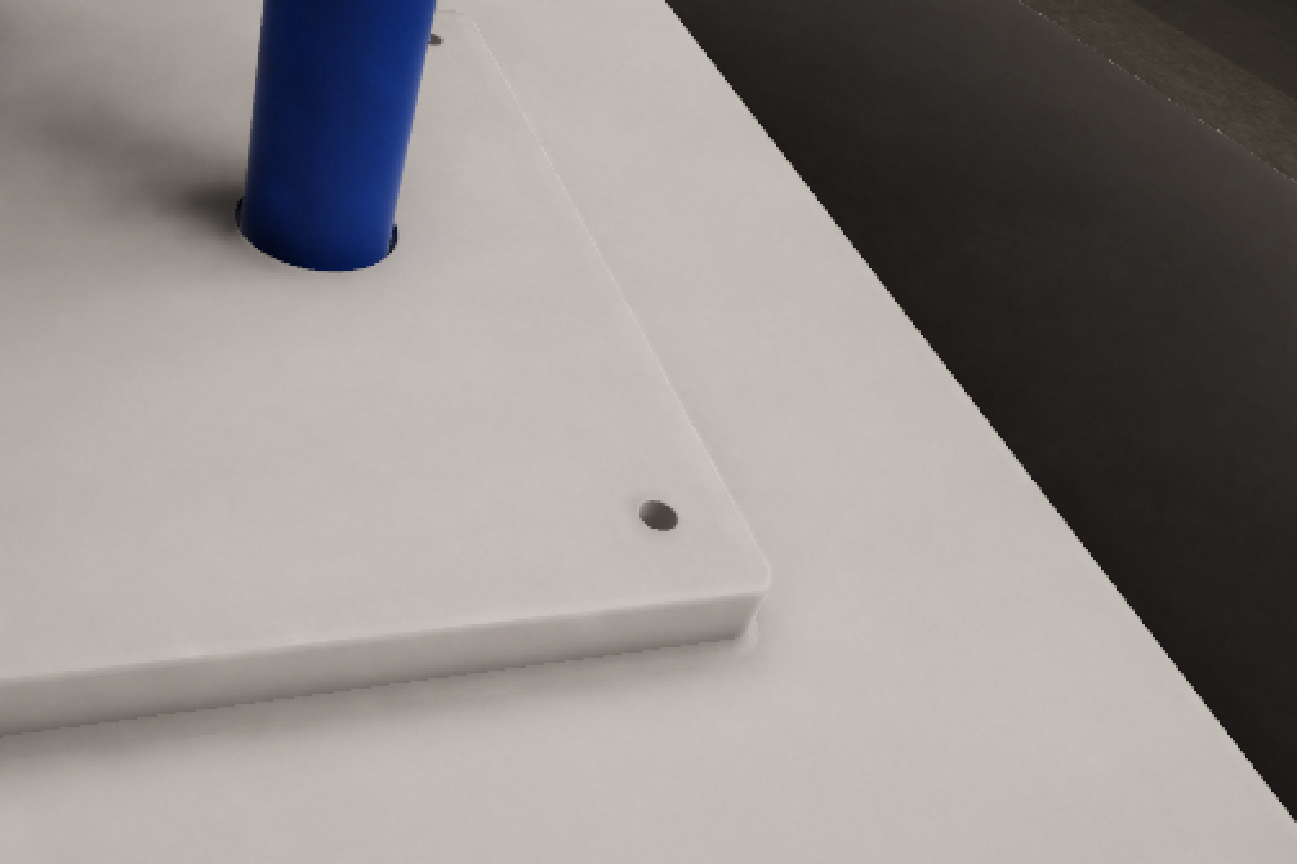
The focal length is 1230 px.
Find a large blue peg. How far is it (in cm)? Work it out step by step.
Position in the image: (328, 73)
Opposite edges: (260, 31), (427, 48)
Apparent size = sqrt((427 - 260)^2 + (48 - 31)^2) = 168 px
Real size: about 1.6 cm
Distance from the camera = focal length * real size / apparent size = 1230 * 1.6 / 168 = 11.7 cm
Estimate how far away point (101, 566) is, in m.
0.094
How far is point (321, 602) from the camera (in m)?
0.097
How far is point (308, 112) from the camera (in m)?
0.117
